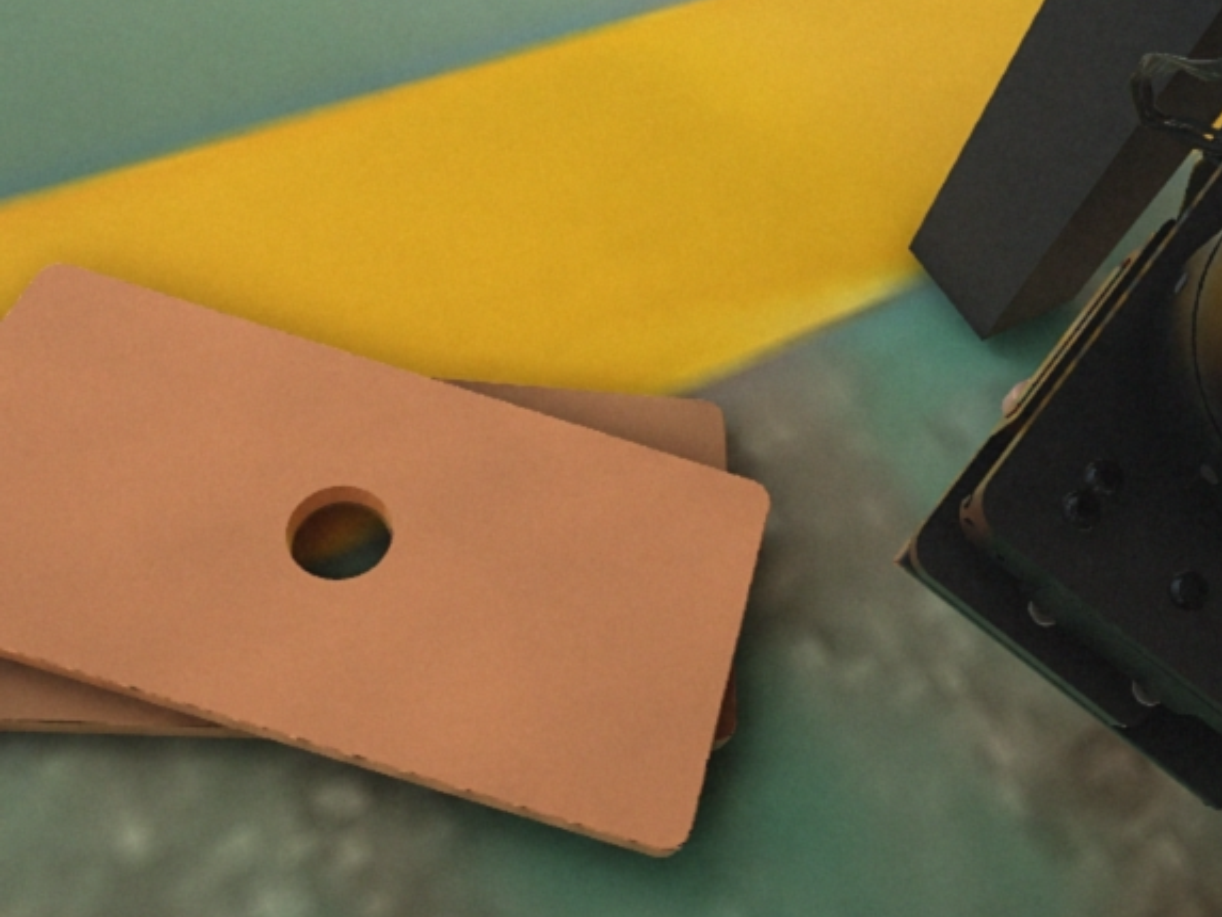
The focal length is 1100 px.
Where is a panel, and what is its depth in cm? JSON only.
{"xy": [581, 709], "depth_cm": 26.0}
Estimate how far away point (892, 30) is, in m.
0.430
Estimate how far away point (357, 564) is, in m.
0.287
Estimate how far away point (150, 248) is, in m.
0.322
